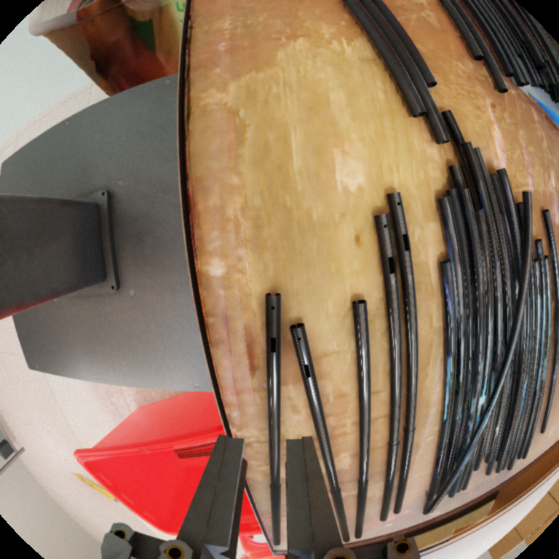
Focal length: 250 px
Note to self: check how much farther point (x=271, y=499) is from the camera than the thin black tube @ (x=272, y=383).
=> 1.1 in.
Distance from the heaped thin tube @ (x=468, y=374) to the thin black tube @ (x=272, y=383)?
(A) 6.1 in
(B) 3.7 in
(C) 1.4 in
(D) 2.2 in
=> A
Which of these two is further from the camera: the heaped thin tube @ (x=468, y=374), point (x=523, y=247)?
(A) the heaped thin tube @ (x=468, y=374)
(B) point (x=523, y=247)
=> A
Find out if point (x=421, y=504) is farther than 5 in from the camera
(A) No
(B) Yes
=> B
